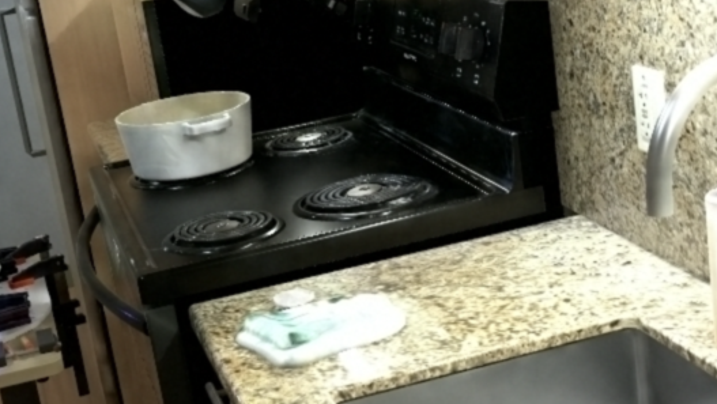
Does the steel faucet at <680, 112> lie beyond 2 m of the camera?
Nope
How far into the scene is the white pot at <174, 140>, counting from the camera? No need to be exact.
Approx. 2.2 m
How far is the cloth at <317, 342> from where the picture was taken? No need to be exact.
Approx. 1.6 m
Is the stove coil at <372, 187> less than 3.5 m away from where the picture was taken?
Yep
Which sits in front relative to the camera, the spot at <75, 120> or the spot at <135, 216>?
The spot at <135, 216>
